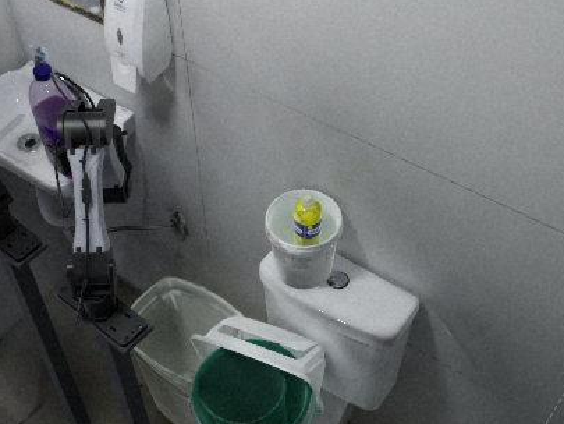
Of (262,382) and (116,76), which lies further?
(262,382)

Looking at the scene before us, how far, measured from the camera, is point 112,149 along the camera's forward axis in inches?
70.17

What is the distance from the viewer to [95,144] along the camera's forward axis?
1.630 metres

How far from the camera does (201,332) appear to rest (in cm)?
256.6

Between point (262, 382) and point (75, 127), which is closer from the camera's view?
point (75, 127)

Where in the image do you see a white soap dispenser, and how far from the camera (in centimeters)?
[127,35], 184.2 centimeters

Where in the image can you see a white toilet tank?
(353, 364)

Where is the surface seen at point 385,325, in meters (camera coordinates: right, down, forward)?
(0.223, 0.246, 1.963)

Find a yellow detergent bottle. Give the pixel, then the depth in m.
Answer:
[305, 211], 1.885 m

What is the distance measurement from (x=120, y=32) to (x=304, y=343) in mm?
799

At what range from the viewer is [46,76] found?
189.6 centimetres

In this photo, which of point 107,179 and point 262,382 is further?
point 262,382

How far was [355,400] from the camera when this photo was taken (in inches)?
87.38

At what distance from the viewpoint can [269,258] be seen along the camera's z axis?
6.835 ft

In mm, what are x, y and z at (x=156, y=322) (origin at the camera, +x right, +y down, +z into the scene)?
(-353, 312, 2507)

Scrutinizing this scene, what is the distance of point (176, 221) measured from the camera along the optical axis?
2438 mm

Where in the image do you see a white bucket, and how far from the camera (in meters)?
(291, 265), 1.951 meters

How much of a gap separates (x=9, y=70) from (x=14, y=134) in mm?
172

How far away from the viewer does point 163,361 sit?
2642 mm

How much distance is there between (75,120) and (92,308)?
0.362 metres

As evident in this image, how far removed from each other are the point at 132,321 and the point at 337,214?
50.7 cm
